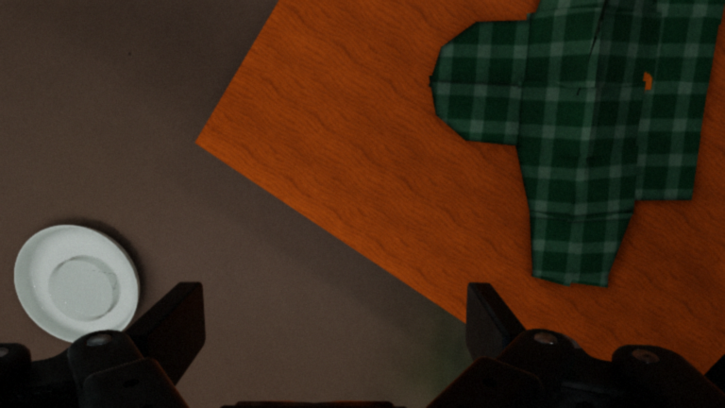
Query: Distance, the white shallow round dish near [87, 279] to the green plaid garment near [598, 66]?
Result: 0.729 meters
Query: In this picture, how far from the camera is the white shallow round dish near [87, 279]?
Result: 0.664 meters
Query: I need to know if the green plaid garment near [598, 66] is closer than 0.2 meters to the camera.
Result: nope
